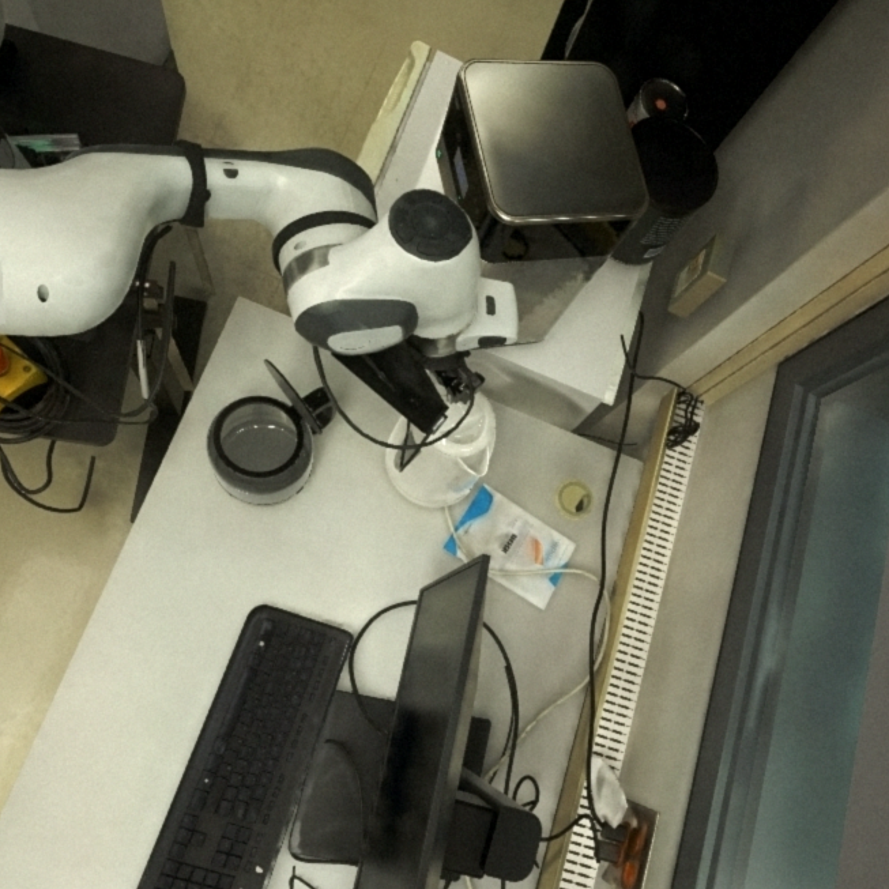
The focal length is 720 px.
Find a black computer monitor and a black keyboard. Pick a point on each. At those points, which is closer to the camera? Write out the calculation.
Black computer monitor: at (421, 842), depth: about 63.0 cm
Black keyboard: at (260, 772), depth: about 102.7 cm
Comparison: 63.0 < 102.7
Closer: black computer monitor
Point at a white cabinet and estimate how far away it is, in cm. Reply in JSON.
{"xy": [405, 91], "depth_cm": 118.2}
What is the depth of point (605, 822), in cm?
98.7
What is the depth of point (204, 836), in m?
0.991
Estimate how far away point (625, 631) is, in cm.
110.5
